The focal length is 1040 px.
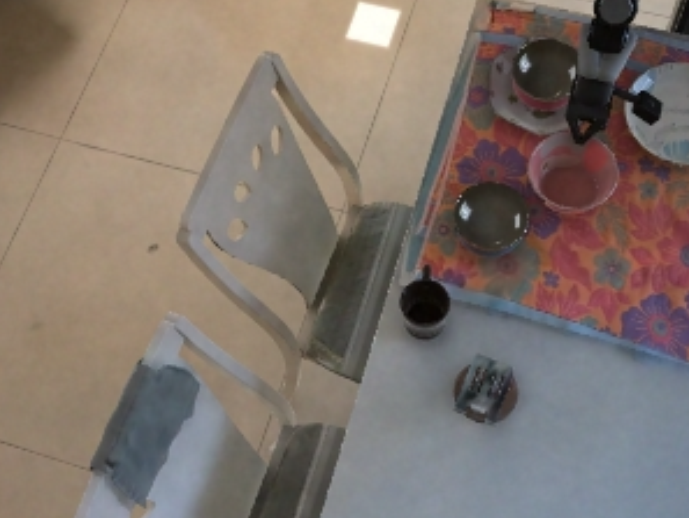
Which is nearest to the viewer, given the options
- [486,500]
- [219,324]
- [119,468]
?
[119,468]

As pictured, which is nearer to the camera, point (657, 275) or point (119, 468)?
point (119, 468)

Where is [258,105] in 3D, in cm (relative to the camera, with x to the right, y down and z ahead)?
(-14.3, -25.6, 173.3)

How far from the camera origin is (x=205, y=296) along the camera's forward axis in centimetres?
254.2

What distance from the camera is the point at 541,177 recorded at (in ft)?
5.738

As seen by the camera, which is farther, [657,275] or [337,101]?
[337,101]

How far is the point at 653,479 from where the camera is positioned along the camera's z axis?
1.566 metres

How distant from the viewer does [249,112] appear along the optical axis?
5.602 feet

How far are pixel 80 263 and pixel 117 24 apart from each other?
0.723 m

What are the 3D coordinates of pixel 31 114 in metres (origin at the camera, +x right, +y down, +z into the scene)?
(-0.841, -0.386, 2.784)

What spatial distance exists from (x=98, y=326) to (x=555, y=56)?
1307 millimetres

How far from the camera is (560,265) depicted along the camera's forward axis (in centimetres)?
170.3

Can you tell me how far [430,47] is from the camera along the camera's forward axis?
2.785 m

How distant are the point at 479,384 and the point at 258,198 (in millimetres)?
510

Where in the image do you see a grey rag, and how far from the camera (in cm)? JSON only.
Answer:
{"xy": [128, 440], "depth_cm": 148.2}

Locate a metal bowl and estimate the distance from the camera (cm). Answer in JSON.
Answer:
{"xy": [492, 214], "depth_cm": 173.3}

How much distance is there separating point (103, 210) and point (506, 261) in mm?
1298

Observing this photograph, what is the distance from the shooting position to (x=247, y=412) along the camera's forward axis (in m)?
2.420

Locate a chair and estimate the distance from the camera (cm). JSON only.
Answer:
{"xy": [321, 256], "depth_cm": 200.5}

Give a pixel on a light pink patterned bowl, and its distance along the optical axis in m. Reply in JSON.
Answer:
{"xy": [574, 184], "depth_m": 1.745}

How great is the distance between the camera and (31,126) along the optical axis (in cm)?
277.0
